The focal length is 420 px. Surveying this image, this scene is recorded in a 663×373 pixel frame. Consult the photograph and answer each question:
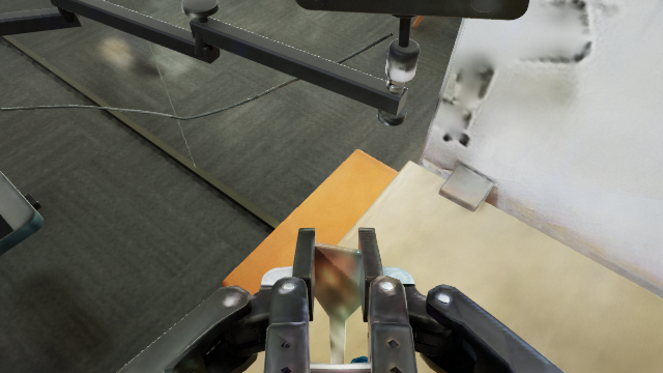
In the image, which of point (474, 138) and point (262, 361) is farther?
point (474, 138)

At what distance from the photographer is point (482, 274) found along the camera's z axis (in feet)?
1.54

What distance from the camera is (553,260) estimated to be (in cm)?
48.4

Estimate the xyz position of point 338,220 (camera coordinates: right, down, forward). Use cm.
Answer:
(1.2, 6.2, 76.9)

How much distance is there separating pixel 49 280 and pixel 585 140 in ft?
4.71

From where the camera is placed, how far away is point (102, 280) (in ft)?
4.16

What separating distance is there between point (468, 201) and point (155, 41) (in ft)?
1.38

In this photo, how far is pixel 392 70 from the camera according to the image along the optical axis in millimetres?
349

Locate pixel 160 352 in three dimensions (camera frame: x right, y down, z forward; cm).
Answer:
(-4.9, 4.7, 11.8)

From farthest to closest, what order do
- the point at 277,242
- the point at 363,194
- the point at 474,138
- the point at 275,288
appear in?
the point at 363,194 → the point at 277,242 → the point at 474,138 → the point at 275,288

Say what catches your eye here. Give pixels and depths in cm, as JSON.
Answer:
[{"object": "utensil", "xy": [330, 267], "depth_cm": 17.5}]

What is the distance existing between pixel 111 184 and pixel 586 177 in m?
1.48

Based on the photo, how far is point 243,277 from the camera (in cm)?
69.5

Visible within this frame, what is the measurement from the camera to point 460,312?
132 millimetres

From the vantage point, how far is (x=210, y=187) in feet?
4.91

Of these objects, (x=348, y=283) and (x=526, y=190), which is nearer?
(x=348, y=283)

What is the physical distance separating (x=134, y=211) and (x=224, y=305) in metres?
1.44

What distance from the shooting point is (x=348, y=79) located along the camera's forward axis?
0.39 m
